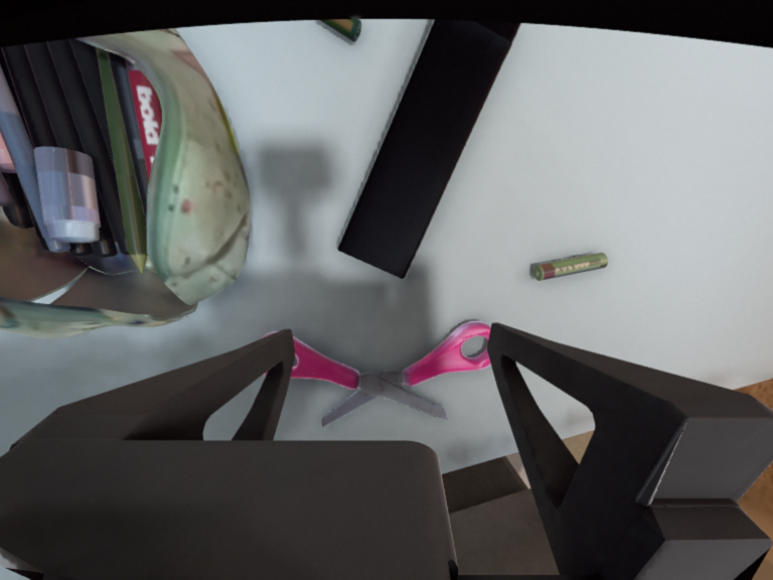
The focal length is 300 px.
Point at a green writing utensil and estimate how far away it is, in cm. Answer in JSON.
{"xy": [128, 207], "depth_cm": 14.8}
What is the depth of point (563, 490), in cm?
8.7
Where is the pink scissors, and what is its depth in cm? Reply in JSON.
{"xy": [307, 355], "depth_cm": 18.2}
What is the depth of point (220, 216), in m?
0.138
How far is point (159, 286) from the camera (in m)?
0.172
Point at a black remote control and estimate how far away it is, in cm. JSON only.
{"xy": [427, 154], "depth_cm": 16.8}
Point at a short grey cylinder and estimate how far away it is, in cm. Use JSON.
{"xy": [67, 195], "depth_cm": 14.2}
